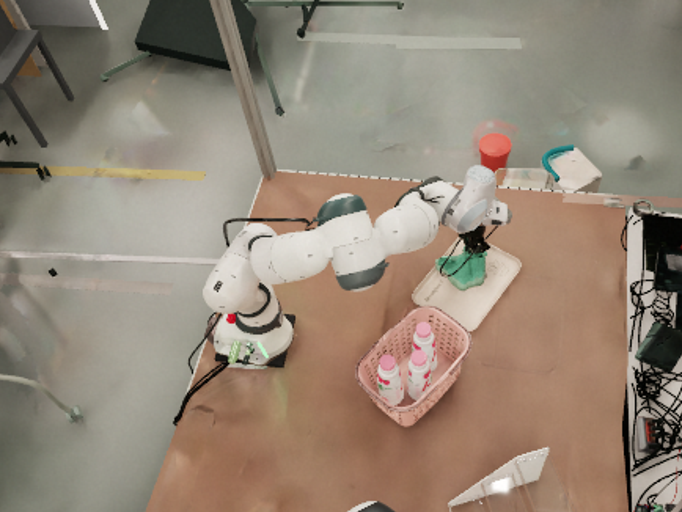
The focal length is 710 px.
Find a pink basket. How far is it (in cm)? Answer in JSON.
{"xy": [447, 362], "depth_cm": 195.9}
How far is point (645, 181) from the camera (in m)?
3.240
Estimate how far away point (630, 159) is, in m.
3.324
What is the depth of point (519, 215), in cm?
224.9
